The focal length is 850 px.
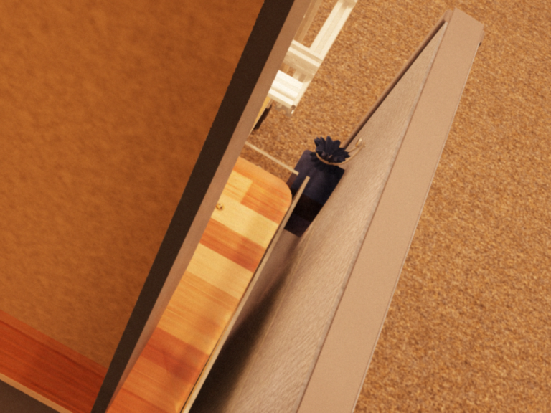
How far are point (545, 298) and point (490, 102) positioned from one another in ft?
1.516

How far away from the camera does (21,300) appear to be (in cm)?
62.0

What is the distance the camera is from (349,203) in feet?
2.245

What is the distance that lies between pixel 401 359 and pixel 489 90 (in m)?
0.707

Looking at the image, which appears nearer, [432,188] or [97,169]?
[97,169]

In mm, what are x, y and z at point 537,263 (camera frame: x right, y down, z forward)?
(490, 106, 1579)

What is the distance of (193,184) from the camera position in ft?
1.224

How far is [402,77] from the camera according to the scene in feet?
2.591

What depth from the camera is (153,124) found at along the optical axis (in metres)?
0.421

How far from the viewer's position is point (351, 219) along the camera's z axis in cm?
63.7

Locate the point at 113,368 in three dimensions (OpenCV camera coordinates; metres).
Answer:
(-0.103, 0.104, 0.541)

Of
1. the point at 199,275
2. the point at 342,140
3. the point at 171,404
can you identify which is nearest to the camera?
the point at 171,404

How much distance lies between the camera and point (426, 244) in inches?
59.74

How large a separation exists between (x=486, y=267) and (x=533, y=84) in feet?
1.761

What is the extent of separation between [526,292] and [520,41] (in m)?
0.675

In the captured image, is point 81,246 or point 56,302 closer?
point 81,246

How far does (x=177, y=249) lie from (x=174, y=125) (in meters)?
0.061

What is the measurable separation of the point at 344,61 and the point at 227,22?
138.1cm

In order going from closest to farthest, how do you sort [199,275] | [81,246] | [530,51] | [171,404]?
[81,246] < [171,404] < [199,275] < [530,51]

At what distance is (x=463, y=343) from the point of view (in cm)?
142.6

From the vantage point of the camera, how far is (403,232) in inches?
22.92

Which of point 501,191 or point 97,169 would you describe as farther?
point 501,191

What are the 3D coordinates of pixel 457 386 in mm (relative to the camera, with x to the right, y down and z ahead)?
(296, 293, 1374)
